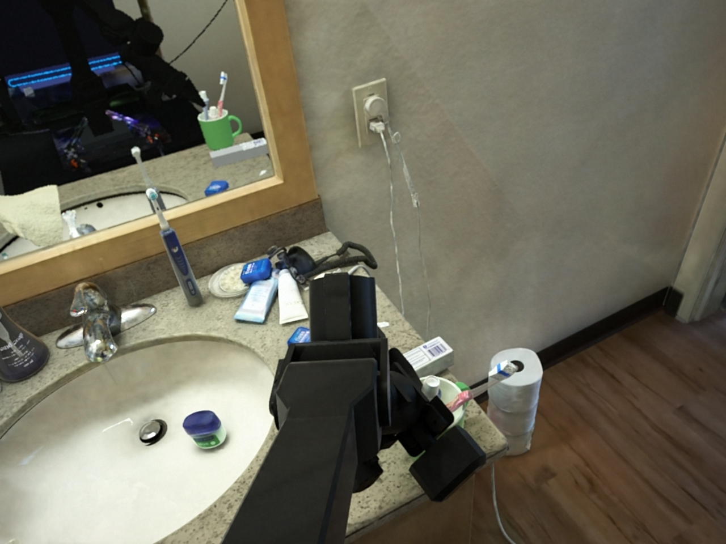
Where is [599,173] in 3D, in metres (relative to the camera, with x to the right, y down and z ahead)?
(0.618, -0.257, 1.377)

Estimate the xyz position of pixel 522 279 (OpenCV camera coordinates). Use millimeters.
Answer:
(445, 21, 1474)

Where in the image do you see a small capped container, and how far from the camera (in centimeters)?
[199,430], 80.9 centimeters

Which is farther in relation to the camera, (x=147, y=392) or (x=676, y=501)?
(x=676, y=501)

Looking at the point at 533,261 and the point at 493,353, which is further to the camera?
the point at 493,353

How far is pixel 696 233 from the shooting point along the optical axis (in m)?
1.735

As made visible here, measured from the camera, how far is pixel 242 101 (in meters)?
0.850

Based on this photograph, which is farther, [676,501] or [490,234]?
[676,501]

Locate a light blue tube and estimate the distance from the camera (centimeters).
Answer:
(259, 309), 87.6 centimeters

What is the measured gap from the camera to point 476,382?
166.3 cm

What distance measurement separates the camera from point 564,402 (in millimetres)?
1688

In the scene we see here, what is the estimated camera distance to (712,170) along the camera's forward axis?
1.619 meters

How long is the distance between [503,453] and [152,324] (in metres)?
0.594

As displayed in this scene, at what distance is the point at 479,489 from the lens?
4.899 feet

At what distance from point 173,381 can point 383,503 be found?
0.491 meters

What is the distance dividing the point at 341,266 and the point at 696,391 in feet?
4.467

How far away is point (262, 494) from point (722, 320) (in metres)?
2.134

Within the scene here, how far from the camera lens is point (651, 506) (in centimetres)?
141.0

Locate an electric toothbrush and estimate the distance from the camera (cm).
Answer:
[173,254], 84.3 cm

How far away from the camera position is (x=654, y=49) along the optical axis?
122.0 centimetres

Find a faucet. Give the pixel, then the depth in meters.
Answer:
[82, 304], 0.756 meters
